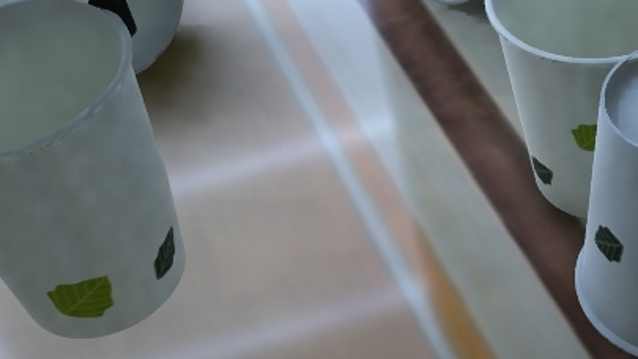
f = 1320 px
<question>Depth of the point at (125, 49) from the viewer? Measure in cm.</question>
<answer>approx. 35.6 centimetres</answer>
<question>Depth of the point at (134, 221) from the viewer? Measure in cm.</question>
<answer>approx. 37.4 centimetres</answer>
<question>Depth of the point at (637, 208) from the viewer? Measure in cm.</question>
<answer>approx. 38.1 centimetres</answer>
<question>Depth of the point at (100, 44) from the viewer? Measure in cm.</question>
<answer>approx. 38.5 centimetres</answer>
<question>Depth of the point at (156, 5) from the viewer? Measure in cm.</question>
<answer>approx. 58.2 centimetres</answer>
